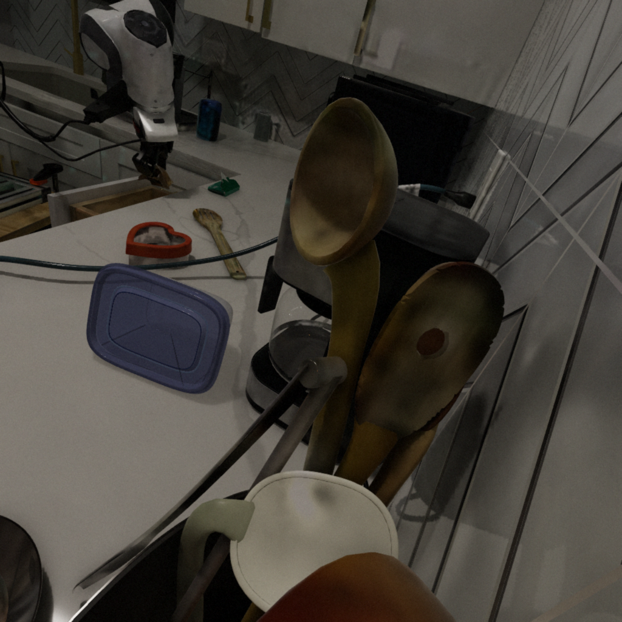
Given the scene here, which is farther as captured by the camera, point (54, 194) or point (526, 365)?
point (54, 194)

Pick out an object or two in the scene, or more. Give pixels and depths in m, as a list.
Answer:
- large wooden spoon (333, 191): 0.195 m

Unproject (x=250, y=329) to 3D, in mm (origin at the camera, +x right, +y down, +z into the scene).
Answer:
(-88, 27, 543)

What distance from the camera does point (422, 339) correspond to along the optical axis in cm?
21.7

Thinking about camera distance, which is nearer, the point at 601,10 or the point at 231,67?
the point at 601,10

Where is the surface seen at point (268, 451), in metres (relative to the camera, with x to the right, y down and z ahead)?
(-0.044, 0.145, 0.386)

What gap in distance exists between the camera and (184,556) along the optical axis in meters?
0.165

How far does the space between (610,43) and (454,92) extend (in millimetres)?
1029

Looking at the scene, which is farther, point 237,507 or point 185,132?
point 185,132

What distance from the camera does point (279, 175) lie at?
126.7cm

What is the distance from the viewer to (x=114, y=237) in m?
0.657

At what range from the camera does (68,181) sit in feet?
4.766

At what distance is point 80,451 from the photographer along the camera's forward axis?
33.7 cm

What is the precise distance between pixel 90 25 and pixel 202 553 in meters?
0.853

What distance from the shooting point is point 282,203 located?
3.411 ft

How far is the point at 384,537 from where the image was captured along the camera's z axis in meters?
0.150

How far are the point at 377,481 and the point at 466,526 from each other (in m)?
0.045

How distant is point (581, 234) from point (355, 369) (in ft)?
0.435
